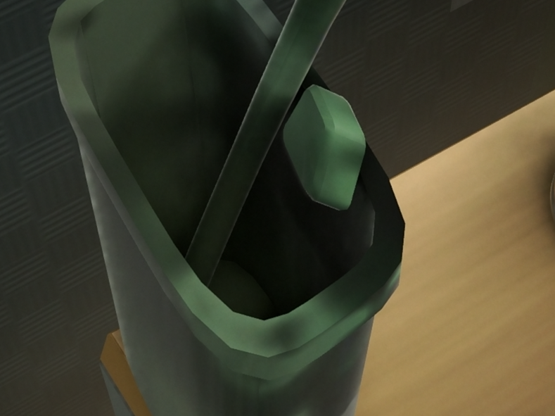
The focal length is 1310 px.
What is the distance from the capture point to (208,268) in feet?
0.967

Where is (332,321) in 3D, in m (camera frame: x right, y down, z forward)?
(0.009, 0.019, 0.223)

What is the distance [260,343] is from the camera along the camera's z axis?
0.221 meters

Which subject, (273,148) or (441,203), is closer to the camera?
(273,148)

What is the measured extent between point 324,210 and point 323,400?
3.9cm

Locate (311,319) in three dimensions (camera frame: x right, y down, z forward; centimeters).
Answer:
(0.6, 1.9, 22.3)

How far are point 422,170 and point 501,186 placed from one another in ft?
0.074

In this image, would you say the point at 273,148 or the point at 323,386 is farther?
the point at 273,148

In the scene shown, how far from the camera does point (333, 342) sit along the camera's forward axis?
8.96 inches

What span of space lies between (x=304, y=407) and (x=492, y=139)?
5.42 inches

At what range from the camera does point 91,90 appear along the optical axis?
0.917ft

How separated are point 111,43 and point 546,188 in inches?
5.53

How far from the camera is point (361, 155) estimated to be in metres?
0.230

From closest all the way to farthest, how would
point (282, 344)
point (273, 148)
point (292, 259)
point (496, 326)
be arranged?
point (282, 344) → point (273, 148) → point (292, 259) → point (496, 326)

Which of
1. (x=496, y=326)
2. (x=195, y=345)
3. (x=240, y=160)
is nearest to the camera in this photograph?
(x=195, y=345)

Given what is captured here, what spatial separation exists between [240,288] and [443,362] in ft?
0.184

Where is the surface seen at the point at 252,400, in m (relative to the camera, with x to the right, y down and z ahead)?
(-0.005, 0.036, 0.244)

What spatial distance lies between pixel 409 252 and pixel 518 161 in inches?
1.71

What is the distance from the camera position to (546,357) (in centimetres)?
33.4

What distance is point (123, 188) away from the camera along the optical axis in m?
0.241

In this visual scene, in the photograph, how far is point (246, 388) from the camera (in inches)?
9.44

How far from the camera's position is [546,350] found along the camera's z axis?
335 mm

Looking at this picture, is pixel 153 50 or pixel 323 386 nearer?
pixel 323 386
